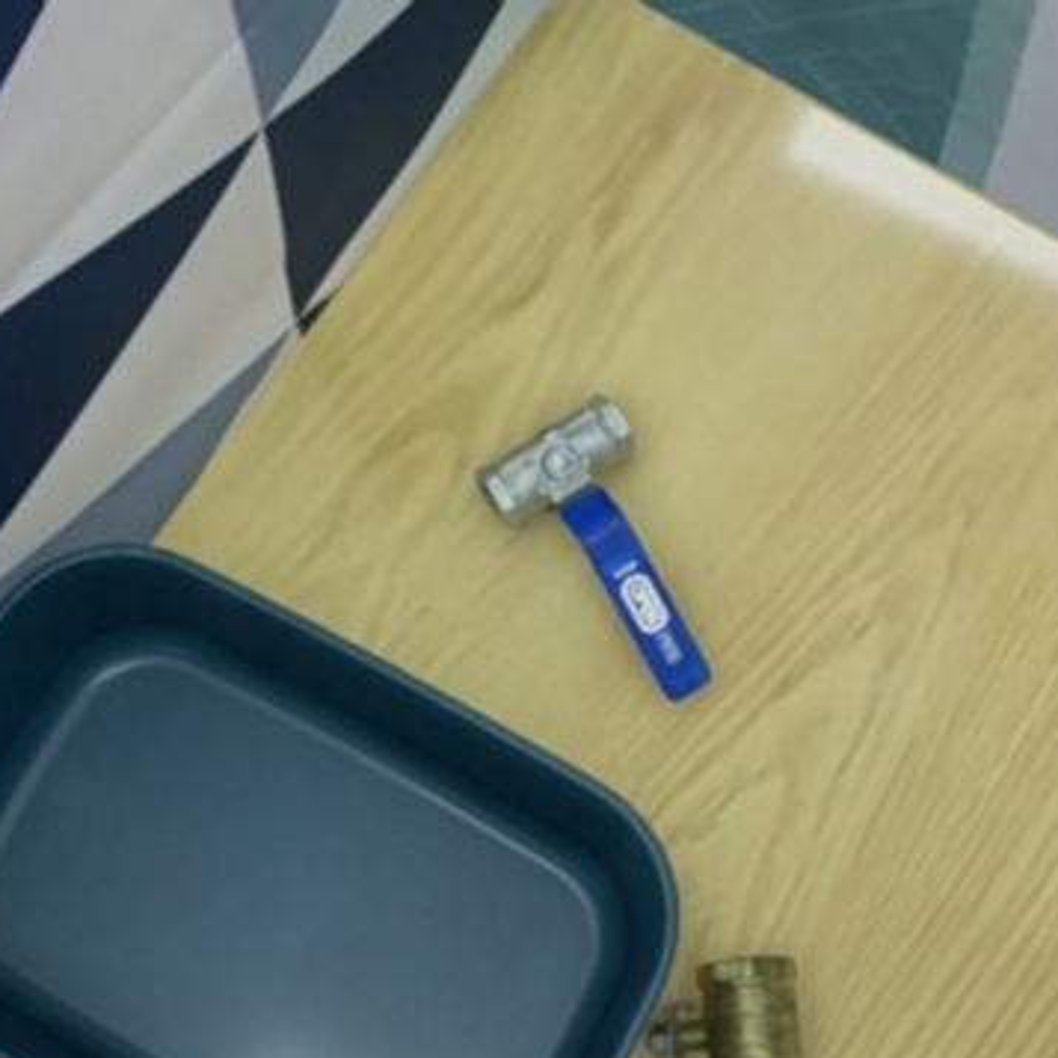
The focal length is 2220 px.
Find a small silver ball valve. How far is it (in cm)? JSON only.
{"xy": [629, 576], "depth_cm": 74.1}
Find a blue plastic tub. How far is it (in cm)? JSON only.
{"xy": [425, 932], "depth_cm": 74.2}
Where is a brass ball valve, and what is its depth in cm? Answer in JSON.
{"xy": [760, 997], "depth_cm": 70.3}
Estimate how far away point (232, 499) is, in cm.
77.9
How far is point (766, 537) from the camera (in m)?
0.766
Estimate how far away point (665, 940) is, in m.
0.672
